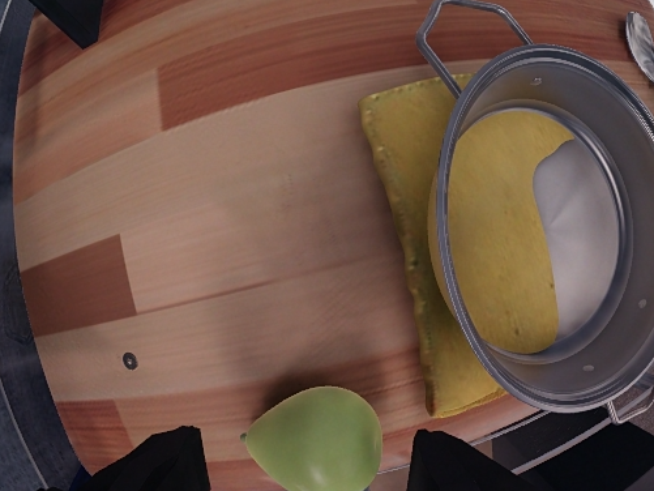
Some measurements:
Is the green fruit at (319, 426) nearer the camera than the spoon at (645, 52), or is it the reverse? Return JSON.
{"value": "green fruit"}
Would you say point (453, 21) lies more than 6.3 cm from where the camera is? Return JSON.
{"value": true}
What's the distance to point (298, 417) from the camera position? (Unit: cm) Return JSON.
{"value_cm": 7.3}
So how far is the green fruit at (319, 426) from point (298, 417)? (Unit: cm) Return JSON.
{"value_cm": 0.6}
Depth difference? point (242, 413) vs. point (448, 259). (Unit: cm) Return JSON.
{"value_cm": 3.5}
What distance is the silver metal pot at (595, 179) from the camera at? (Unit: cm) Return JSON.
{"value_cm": 9.2}
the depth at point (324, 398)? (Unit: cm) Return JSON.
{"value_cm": 7.8}
